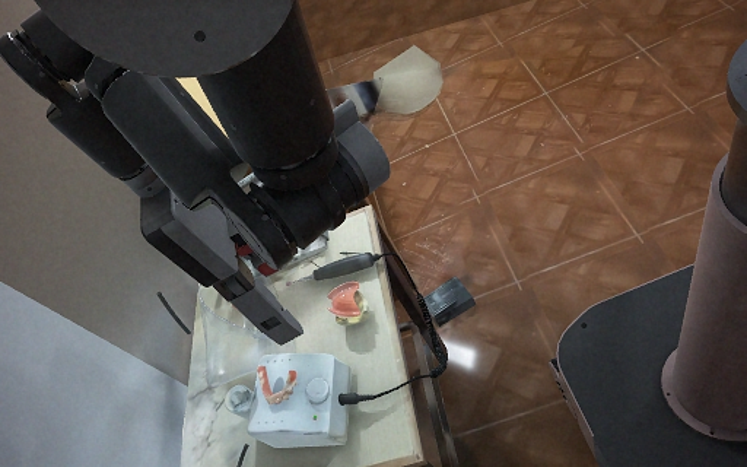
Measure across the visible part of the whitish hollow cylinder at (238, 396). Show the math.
Physical size ≈ 4.0 cm
Edge pixels: (236, 414), (241, 385)
Size in the image = √((241 − 236)² + (414 − 385)²) = 29 px
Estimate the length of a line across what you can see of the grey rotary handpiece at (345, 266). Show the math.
Physical size ≈ 15.2 cm
Edge pixels: (301, 281), (380, 255)
Size in the image = √((380 − 301)² + (281 − 255)²) = 83 px
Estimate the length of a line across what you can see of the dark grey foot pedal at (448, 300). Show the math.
Physical size ≈ 9.8 cm
Edge pixels: (439, 286), (457, 314)
Size in the image = √((457 − 439)² + (314 − 286)²) = 33 px
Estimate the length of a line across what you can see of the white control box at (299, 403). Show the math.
Physical size ≈ 12.9 cm
Edge pixels: (296, 446), (303, 353)
Size in the image = √((303 − 296)² + (446 − 353)²) = 93 px
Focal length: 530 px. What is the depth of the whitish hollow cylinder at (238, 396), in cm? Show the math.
Distance = focal length × physical size ÷ size in the image = 530 × 4.0 ÷ 29 = 73.1 cm
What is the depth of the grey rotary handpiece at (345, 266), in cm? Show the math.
Distance = focal length × physical size ÷ size in the image = 530 × 15.2 ÷ 83 = 97.1 cm
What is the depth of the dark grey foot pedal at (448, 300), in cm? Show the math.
Distance = focal length × physical size ÷ size in the image = 530 × 9.8 ÷ 33 = 157.4 cm
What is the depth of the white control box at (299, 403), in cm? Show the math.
Distance = focal length × physical size ÷ size in the image = 530 × 12.9 ÷ 93 = 73.5 cm
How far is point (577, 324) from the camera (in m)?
1.138
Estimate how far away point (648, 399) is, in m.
1.008
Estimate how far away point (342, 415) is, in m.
0.752
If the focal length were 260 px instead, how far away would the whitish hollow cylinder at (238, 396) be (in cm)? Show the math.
Distance = focal length × physical size ÷ size in the image = 260 × 4.0 ÷ 29 = 35.9 cm
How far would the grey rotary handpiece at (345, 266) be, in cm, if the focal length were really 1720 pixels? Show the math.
Distance = focal length × physical size ÷ size in the image = 1720 × 15.2 ÷ 83 = 315.0 cm
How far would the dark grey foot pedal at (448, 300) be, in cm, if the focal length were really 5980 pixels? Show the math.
Distance = focal length × physical size ÷ size in the image = 5980 × 9.8 ÷ 33 = 1775.9 cm
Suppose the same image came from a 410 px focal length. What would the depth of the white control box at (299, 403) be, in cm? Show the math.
Distance = focal length × physical size ÷ size in the image = 410 × 12.9 ÷ 93 = 56.9 cm
